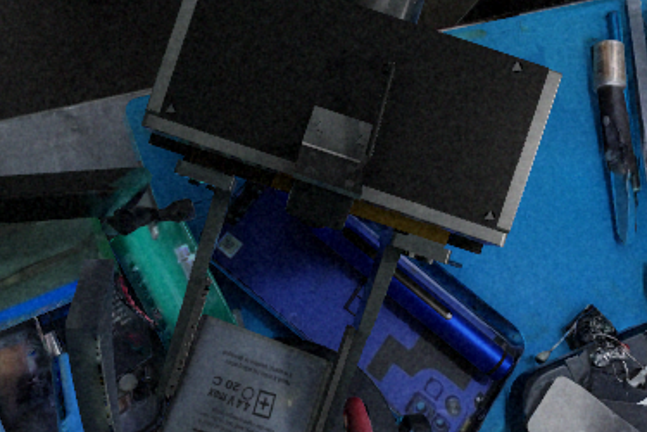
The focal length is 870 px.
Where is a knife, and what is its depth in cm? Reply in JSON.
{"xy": [613, 75], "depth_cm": 52.2}
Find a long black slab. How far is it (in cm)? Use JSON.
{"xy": [109, 189], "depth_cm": 31.4}
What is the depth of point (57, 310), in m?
0.419
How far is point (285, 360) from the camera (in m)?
0.395
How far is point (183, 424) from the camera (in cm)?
38.4
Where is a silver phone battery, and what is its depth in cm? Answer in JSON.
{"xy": [247, 391], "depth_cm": 39.0}
